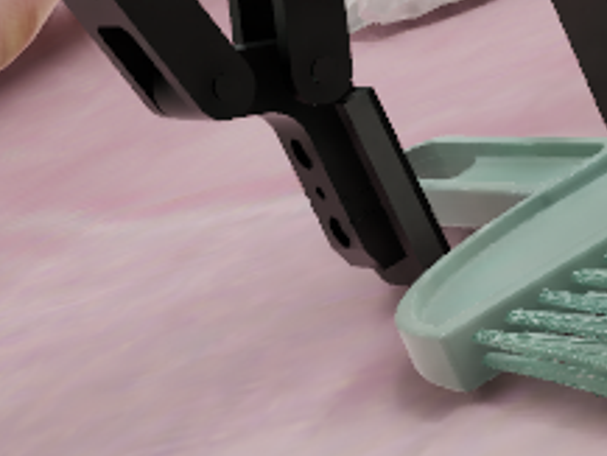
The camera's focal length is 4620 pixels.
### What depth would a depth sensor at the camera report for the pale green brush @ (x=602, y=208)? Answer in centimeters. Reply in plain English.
The distance from the camera to the pale green brush @ (x=602, y=208) is 80.1cm.

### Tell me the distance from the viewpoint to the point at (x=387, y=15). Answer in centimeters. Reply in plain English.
The range from the camera to the point at (x=387, y=15) is 105.2cm.

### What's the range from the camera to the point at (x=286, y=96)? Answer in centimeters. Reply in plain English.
From where the picture was taken, the point at (x=286, y=96) is about 81.7cm away.

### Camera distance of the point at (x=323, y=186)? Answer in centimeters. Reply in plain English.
The range from the camera to the point at (x=323, y=186) is 82.6cm.

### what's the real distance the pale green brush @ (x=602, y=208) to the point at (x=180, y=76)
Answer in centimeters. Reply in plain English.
The direct distance between the pale green brush @ (x=602, y=208) and the point at (x=180, y=76) works out to 7.7cm.

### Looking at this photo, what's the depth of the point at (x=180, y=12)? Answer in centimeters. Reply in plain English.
The image puts the point at (x=180, y=12) at a depth of 80.3cm.

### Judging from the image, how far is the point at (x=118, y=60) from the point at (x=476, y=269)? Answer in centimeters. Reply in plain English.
The 3D distance between the point at (x=118, y=60) and the point at (x=476, y=269) comes to 7.5cm.

